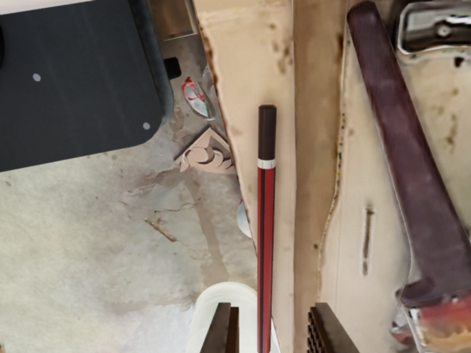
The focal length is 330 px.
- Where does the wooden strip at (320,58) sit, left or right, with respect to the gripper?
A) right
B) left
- A
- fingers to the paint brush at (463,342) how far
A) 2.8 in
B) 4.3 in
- B
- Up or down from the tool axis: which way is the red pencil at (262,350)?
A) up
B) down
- B
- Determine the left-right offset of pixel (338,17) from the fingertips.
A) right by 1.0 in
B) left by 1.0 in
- A
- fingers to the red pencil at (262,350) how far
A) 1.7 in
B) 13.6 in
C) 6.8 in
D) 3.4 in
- D
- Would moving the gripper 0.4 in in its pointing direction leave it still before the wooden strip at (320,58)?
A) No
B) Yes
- B
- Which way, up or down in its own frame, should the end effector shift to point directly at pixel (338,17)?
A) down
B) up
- B
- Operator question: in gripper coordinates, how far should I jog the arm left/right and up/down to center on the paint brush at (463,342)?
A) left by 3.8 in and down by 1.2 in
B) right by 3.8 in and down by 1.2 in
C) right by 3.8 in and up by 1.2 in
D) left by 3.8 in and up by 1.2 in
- B
